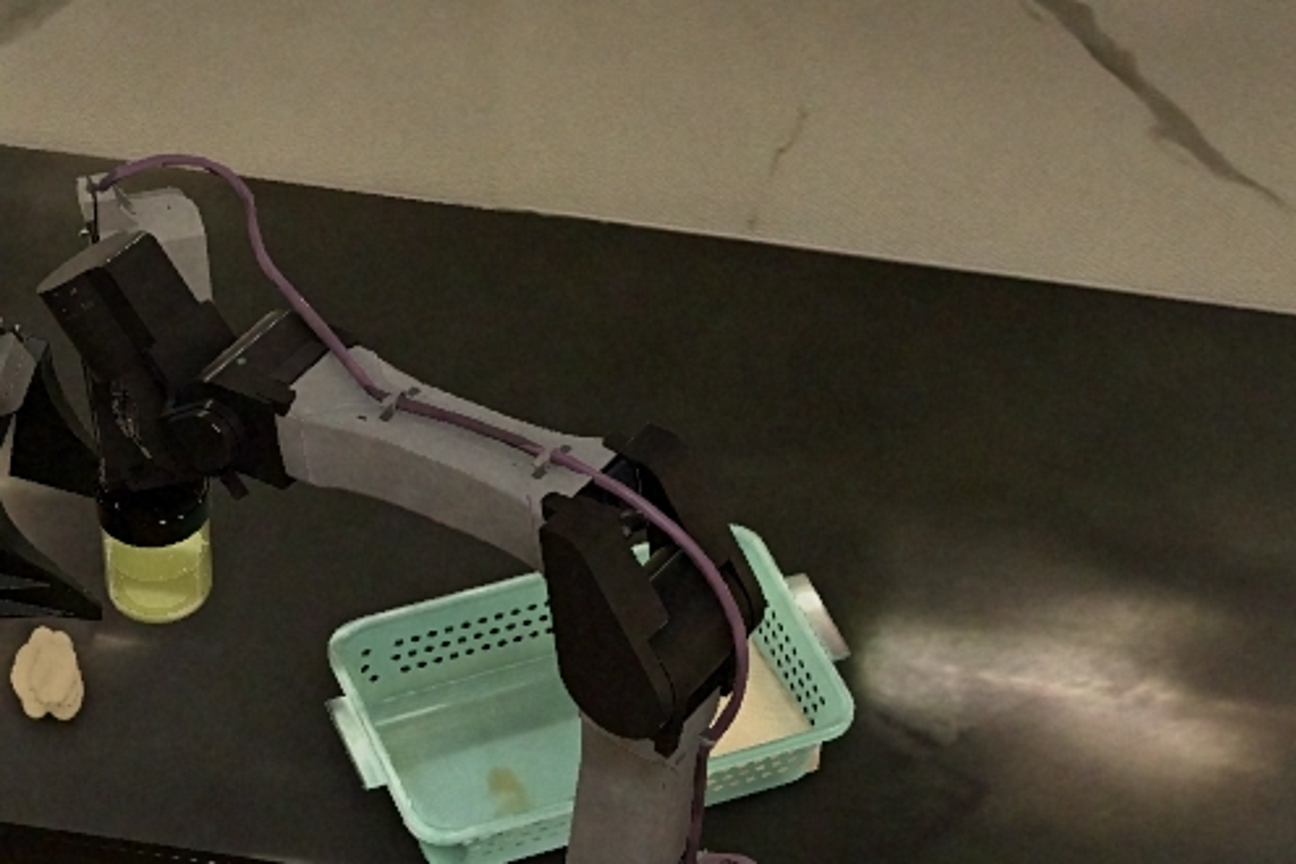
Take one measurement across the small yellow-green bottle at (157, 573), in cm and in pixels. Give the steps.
True size ≈ 6.1 cm
Opposite edges: (105, 579), (211, 568)
Size in the image = √((211 − 105)² + (579 − 568)²) = 107 px
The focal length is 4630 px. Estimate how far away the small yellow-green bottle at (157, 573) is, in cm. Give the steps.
Distance from the camera = focal length × true size ÷ size in the image = 4630 × 6.1 ÷ 107 = 264.0 cm
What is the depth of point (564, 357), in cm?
298.4
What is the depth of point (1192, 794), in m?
2.728
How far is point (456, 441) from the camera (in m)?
2.288
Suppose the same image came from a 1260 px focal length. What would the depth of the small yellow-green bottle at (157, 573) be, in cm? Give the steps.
Distance from the camera = focal length × true size ÷ size in the image = 1260 × 6.1 ÷ 107 = 71.8 cm
